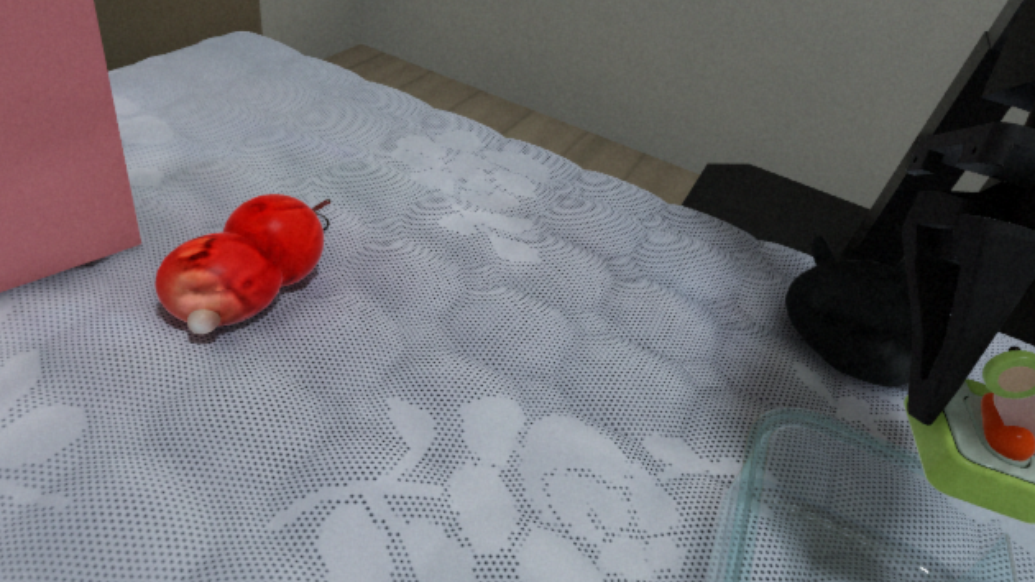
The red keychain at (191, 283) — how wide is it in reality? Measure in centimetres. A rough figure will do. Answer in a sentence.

To grasp the red keychain at (191, 283), the gripper must open about 5 cm.

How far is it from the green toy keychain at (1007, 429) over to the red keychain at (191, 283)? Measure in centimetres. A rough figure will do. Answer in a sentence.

The distance of the green toy keychain at (1007, 429) from the red keychain at (191, 283) is about 34 cm.

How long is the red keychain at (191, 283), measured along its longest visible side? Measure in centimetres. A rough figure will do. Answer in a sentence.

The maximum extent of the red keychain at (191, 283) is roughly 10 cm.

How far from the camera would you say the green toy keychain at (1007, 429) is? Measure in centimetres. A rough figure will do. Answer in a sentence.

In this image, the depth of the green toy keychain at (1007, 429) is roughly 24 cm.

